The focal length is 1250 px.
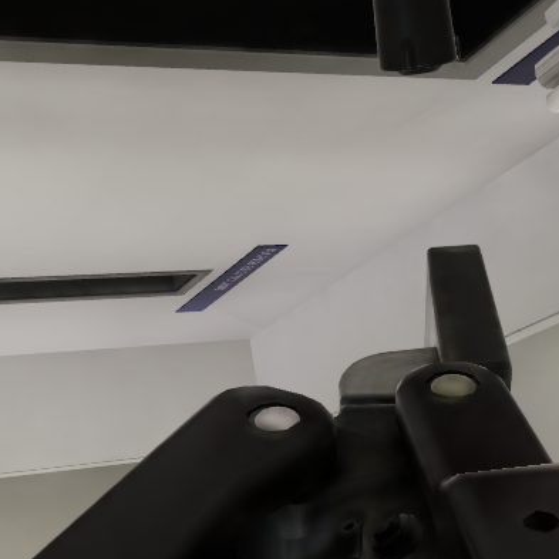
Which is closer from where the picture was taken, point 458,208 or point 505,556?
point 505,556

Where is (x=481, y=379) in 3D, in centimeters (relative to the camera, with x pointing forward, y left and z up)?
(12.8, -2.1, -1.0)

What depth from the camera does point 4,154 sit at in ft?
2.116

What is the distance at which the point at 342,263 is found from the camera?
0.975 m

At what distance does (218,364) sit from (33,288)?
0.284 metres

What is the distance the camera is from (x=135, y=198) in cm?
74.5

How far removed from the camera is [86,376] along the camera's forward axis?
111.6cm

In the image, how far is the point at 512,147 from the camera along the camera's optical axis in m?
0.766

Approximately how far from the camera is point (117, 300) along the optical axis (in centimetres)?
97.2

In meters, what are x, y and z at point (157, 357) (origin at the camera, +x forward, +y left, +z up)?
(1.148, 0.112, -0.072)

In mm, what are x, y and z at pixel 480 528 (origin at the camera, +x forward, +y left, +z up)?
(98, -16, -20)

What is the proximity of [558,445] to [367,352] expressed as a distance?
20.8cm

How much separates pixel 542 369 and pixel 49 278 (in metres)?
0.346

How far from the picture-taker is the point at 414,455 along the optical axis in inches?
4.74

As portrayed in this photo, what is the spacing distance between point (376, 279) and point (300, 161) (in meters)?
0.261

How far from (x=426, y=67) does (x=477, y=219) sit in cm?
56.3

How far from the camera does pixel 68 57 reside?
1.792 feet

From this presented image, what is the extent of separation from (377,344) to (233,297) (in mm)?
130

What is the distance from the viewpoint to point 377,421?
13.2 centimetres
